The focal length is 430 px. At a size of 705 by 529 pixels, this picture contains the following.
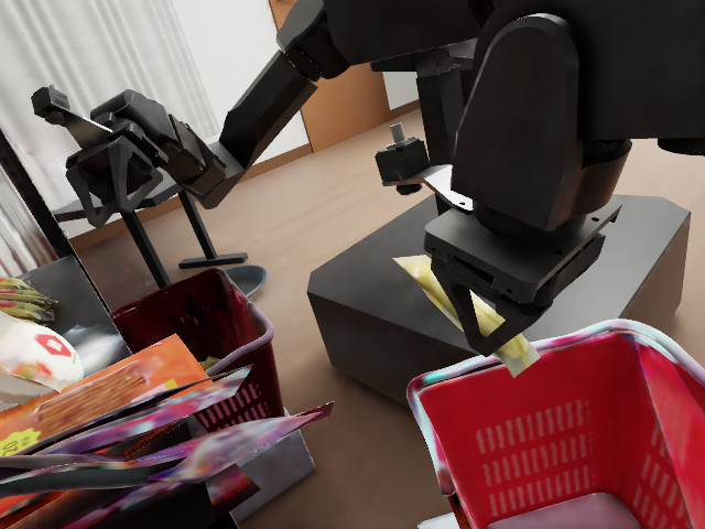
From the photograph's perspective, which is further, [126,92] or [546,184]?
[126,92]

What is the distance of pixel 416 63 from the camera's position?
77.6 centimetres

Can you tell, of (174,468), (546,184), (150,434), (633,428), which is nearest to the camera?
(546,184)

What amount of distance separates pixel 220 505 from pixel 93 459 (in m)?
0.07

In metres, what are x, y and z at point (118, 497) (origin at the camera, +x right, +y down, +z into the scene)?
(-0.136, 0.136, 0.253)

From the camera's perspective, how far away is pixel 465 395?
456mm

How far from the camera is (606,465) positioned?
50.8cm

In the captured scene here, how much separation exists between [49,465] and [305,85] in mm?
729

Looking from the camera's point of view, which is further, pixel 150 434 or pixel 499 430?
pixel 499 430

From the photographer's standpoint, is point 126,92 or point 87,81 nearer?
point 126,92

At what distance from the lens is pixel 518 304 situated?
22.4cm

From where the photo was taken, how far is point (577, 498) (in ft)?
1.71

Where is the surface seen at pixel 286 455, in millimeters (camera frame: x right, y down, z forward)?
(-115, 336, 764)

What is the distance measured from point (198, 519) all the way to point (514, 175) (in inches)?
9.11

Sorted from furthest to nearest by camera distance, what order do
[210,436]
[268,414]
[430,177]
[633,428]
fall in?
[268,414] > [633,428] > [430,177] > [210,436]

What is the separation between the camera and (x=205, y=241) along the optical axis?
1773 mm

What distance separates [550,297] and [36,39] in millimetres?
1727

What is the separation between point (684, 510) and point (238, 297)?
68.2 centimetres

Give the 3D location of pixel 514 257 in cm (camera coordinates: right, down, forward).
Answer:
(7.8, -0.3, 20.9)

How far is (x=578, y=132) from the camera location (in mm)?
166

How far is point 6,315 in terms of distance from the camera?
42.7cm

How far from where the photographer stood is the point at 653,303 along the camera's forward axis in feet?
2.47

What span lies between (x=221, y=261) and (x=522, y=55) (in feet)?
5.70
